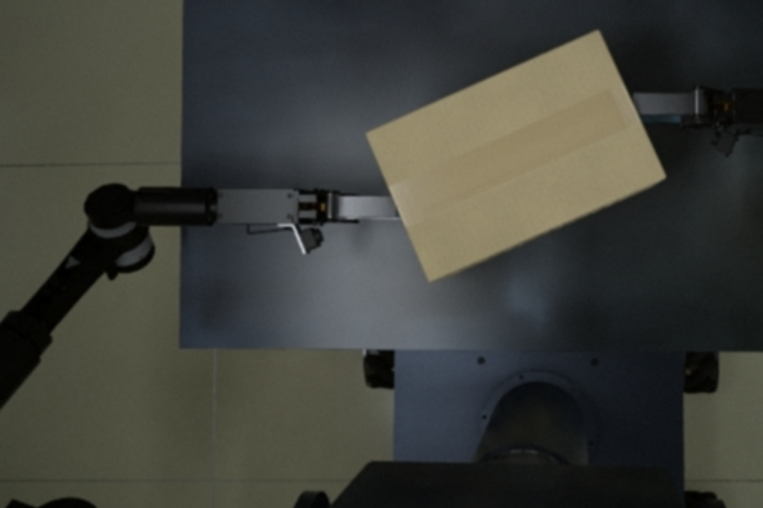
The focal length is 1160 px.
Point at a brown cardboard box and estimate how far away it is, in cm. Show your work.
Location: (487, 172)
Opposite edges: (397, 209), (633, 104)
Size in pixels = sqrt((633 - 397)^2 + (209 - 104)^2) = 258 px
Physical size: about 28.4 cm
Distance from the camera = focal length * physical size / size in pixels = 1160 * 28.4 / 258 = 127.7 cm
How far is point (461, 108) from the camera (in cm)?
128.8
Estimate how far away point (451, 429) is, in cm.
191.8
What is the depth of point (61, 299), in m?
1.302
